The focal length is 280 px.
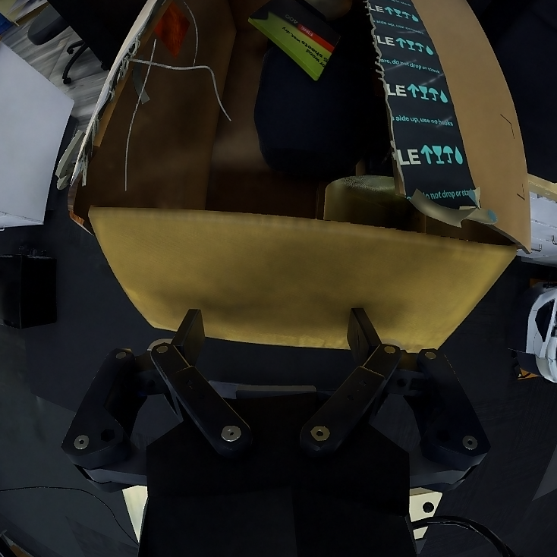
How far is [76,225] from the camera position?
4.206 feet

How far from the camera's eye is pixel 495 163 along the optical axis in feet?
0.313

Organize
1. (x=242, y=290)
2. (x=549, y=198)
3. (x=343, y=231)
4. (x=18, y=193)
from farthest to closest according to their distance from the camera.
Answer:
1. (x=18, y=193)
2. (x=549, y=198)
3. (x=242, y=290)
4. (x=343, y=231)

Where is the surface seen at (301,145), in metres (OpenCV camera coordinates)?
(0.022, -0.125, 0.244)

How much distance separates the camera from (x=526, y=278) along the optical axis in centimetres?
119.2

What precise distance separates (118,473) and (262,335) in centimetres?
12.9

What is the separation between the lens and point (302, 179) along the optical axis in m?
0.334

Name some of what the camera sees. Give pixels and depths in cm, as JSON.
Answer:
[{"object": "dark pouch", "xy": [297, 117], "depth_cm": 23.0}]

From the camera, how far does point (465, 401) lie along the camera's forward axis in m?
0.081

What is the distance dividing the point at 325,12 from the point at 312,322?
0.365m

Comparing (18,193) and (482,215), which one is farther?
(18,193)

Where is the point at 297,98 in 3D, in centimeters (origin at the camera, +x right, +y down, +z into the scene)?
(1.8, -16.4, 22.1)

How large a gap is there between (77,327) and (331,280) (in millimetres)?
1623

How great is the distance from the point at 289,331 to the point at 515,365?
68.36 inches

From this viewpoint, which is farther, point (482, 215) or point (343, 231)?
point (343, 231)

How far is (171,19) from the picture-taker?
166 millimetres

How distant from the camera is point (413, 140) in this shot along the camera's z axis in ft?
0.271

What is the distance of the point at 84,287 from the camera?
4.169 ft
